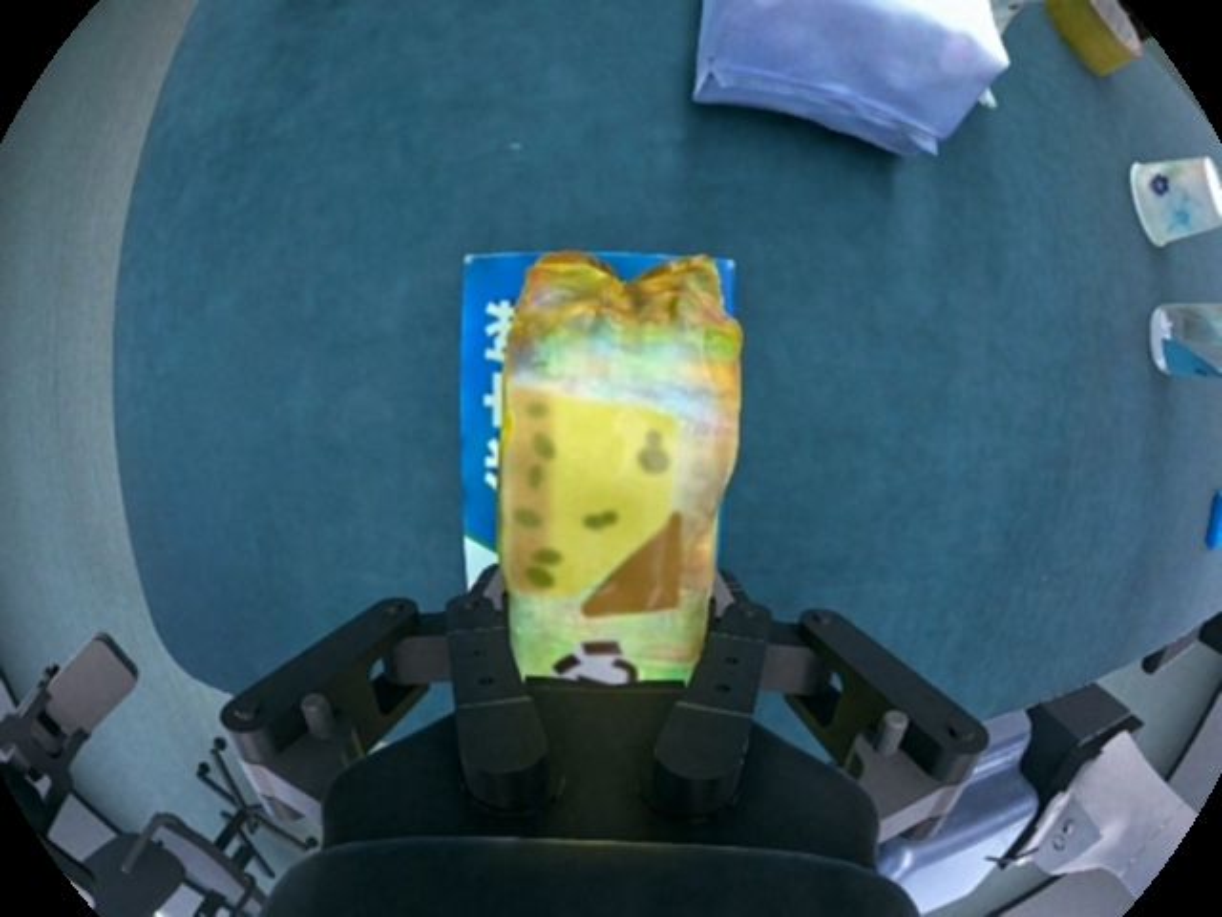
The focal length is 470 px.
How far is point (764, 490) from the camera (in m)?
0.215
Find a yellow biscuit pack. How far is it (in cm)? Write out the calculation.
Pixel: (619, 430)
Endpoints: (498, 461), (731, 474)
Size in pixels = √((731 − 498)² + (474 − 461)²) = 233 px
Real size ≈ 5.6 cm
Depth = focal length × real size ÷ size in pixels = 470 × 5.6 ÷ 233 = 11.3 cm
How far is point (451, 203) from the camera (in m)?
0.191
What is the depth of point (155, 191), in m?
0.180
